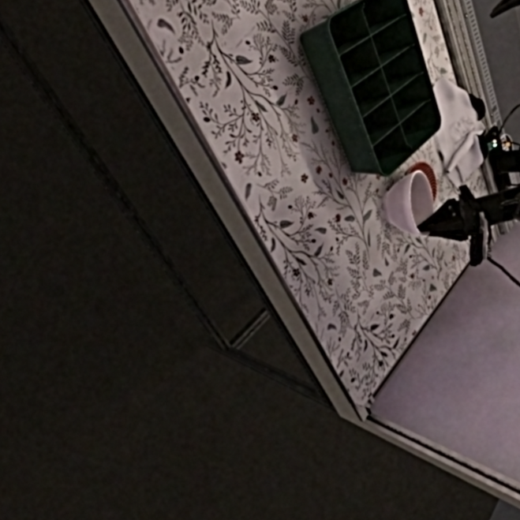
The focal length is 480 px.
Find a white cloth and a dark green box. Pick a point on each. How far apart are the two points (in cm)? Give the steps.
White cloth: at (463, 123), depth ≈ 123.6 cm
Dark green box: at (396, 95), depth ≈ 104.7 cm
Offset in the image plane ≈ 20.9 cm
Depth offset = 123.6 - 104.7 = 18.9 cm
Distance = √(offset in the image plane² + depth offset²) = √(20.9² + 18.9²) = 28.2 cm
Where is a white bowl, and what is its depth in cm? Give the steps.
Pixel: (413, 191)
Edges: (408, 174), (408, 232)
Span in the image = 232 - 174 = 58 px
Real span ≈ 10.2 cm
Depth = focal length × real span / span in the image = 480 × 10.2 / 58 = 84.4 cm
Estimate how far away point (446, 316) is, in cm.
128.0
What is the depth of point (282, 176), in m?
0.856
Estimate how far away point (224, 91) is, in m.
0.763
